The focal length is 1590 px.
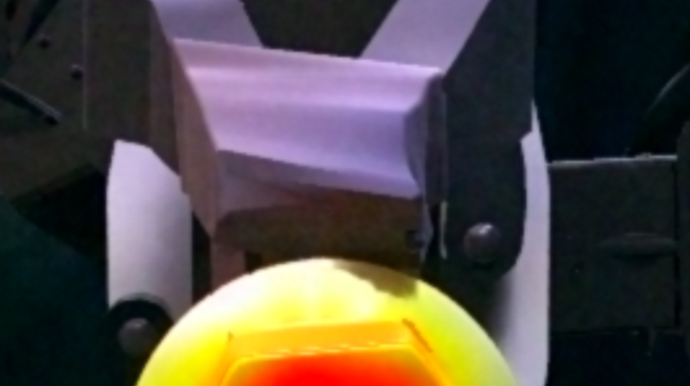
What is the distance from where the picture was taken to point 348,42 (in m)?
0.198

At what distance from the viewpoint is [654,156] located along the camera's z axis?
10.56 inches

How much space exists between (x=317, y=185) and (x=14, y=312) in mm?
713

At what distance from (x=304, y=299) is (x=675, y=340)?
61.5 cm

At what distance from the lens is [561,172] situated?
0.260 metres

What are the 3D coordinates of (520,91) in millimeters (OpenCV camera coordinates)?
(20, -12, 187)

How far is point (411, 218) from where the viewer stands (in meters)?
0.129

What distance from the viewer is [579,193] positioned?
26.1 centimetres

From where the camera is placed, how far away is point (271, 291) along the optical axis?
13.1cm

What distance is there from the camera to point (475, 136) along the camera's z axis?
16.6 centimetres

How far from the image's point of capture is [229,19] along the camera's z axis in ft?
0.561

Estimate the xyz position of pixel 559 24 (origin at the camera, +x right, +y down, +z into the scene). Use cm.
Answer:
(9.6, -7.6, 72.3)

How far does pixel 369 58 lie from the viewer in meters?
0.157

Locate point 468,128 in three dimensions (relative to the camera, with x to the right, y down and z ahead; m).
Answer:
(0.012, -0.007, 0.162)
